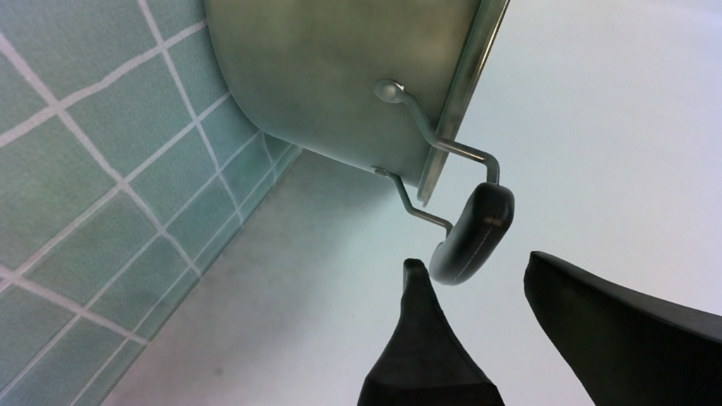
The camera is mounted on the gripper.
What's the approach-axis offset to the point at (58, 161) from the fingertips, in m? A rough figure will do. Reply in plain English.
Along the gripper's pointing direction, the point at (58, 161) lies ahead of the fingertips by 0.01 metres.

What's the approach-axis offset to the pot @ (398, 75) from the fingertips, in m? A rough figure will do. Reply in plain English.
Along the gripper's pointing direction, the pot @ (398, 75) lies ahead of the fingertips by 0.03 metres.

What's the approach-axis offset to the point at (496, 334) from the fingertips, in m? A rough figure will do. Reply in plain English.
Along the gripper's pointing direction, the point at (496, 334) lies ahead of the fingertips by 0.07 metres.

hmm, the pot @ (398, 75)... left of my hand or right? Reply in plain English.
Horizontally, the pot @ (398, 75) is offset from the gripper to the left.

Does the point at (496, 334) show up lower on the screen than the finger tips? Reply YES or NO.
YES.

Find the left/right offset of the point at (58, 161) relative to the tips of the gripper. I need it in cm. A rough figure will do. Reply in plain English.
Seen from the wrist camera, the point at (58, 161) is offset from the fingertips by 15 centimetres to the left.

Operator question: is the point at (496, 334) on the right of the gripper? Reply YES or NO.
YES

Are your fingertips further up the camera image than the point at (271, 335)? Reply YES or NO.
YES.

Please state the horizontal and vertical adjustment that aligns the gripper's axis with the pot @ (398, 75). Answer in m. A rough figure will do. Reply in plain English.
In the end effector's frame, pointing the fingers straight at the pot @ (398, 75) calls for a shift of 0.03 metres to the left and 0.07 metres up.

